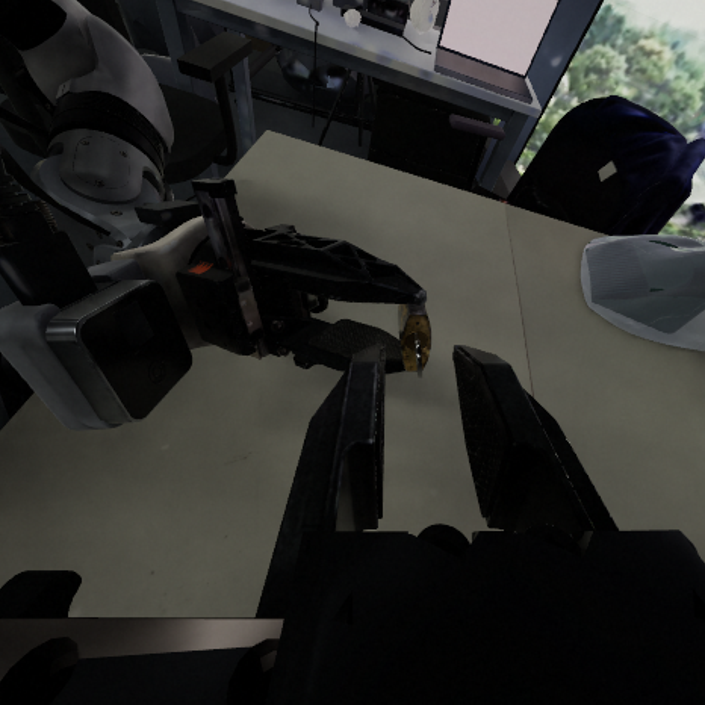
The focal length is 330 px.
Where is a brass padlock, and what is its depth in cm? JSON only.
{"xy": [412, 324], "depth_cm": 11.3}
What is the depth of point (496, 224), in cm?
50.7
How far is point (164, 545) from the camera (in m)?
0.20
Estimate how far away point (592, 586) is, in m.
0.03
